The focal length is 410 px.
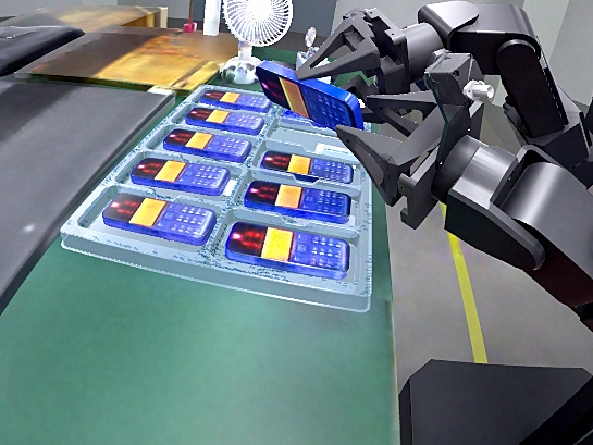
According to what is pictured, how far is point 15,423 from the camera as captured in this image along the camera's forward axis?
9.66 inches

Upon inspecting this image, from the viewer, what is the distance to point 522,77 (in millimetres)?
367

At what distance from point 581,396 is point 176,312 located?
28.00 inches

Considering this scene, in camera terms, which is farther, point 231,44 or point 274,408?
point 231,44

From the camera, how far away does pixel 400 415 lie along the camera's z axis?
2.893ft

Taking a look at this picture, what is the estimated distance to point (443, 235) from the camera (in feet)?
5.732

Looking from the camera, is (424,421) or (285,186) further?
(424,421)

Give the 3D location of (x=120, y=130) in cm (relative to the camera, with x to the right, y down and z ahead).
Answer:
(-27.6, -14.1, 59.2)

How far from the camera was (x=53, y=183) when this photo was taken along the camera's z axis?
1.528ft

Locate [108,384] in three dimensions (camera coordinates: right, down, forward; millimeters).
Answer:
(-154, 130, 293)

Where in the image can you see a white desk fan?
(256,0)

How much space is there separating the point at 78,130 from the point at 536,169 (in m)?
0.619

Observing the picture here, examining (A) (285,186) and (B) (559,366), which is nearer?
(A) (285,186)

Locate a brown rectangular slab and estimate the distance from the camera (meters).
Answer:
(96, 65), 0.818 meters

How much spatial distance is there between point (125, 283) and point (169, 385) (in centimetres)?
12.3

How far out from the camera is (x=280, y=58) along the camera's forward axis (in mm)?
1039

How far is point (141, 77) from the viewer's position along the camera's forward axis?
2.536ft

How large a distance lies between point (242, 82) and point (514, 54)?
60.1cm

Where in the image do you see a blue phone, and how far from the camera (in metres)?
[140, 214], 0.436 metres

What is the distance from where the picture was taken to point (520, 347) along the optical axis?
4.160 feet
